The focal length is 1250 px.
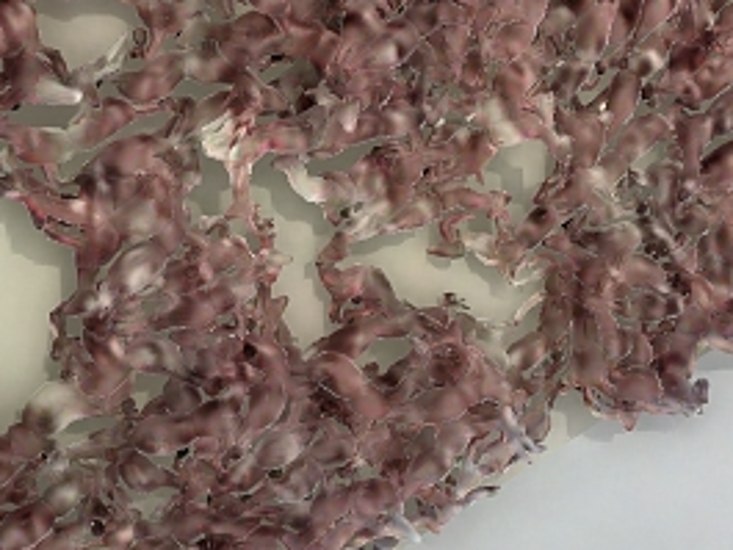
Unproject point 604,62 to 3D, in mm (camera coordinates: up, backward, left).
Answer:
(70, -409, -77)

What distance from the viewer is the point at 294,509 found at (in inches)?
16.62

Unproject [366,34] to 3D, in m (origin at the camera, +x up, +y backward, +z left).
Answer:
(0.069, -0.355, 0.000)

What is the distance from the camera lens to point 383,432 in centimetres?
41.9

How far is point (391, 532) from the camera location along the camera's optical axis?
1.412 feet

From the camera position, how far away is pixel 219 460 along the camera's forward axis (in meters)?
0.400

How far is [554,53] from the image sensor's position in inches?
15.74

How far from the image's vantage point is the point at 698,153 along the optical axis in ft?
1.421

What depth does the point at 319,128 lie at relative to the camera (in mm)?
368

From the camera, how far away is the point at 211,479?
1.330ft

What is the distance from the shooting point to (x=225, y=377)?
1.280 ft

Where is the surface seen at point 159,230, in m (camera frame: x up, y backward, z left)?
(0.013, -0.365, 0.061)
